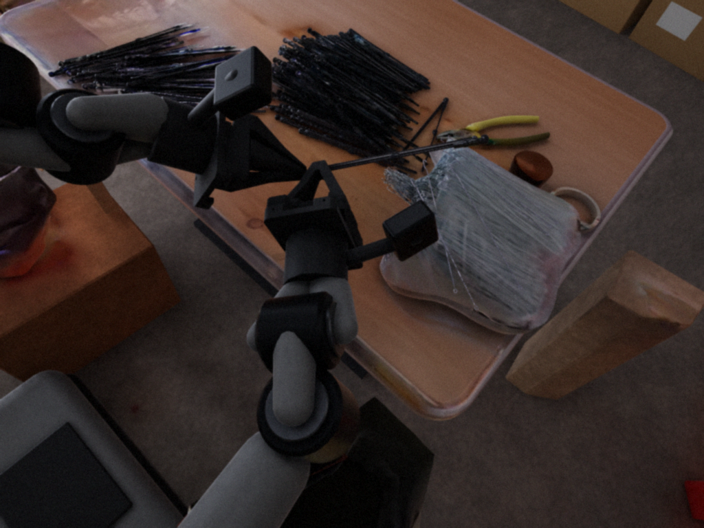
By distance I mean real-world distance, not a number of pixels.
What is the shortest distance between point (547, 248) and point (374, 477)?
55.9 cm

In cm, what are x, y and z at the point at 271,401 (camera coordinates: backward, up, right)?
(-31.6, -9.6, -5.7)

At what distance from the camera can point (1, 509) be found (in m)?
0.737

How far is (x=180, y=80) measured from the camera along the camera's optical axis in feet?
2.357

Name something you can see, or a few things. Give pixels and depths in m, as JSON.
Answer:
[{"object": "thin black rod", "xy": [312, 82], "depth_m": 0.693}]

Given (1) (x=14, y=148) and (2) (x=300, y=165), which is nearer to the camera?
(1) (x=14, y=148)

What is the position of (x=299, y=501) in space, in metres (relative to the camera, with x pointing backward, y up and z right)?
(-0.820, -0.432, -0.096)

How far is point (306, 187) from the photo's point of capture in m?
0.445

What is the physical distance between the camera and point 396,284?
537 millimetres

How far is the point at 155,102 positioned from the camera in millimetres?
363

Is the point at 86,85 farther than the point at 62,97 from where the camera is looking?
Yes

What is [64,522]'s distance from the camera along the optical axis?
0.736 metres

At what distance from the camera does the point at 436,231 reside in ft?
1.297

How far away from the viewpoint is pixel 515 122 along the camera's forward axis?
75.2 centimetres

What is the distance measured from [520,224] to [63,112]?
47.7 centimetres

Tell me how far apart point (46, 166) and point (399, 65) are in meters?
0.621

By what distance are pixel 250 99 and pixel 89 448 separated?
0.757 m

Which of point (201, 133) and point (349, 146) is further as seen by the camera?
point (349, 146)
